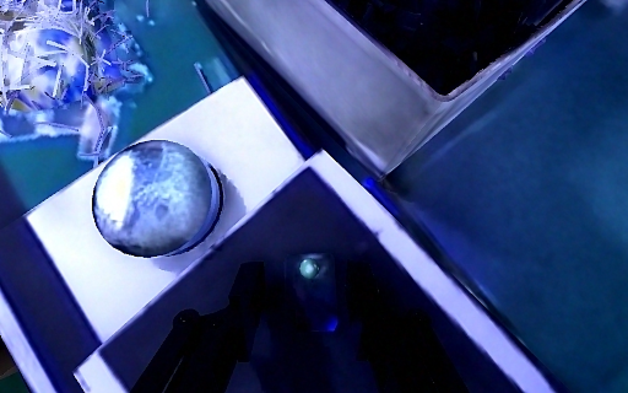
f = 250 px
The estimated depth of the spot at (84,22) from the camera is 139 mm.
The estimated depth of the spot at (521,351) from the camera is 111 mm.
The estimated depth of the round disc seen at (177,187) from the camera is 110 mm.
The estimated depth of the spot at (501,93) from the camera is 143 mm.
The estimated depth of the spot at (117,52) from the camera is 147 mm.
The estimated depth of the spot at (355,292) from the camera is 89 mm.
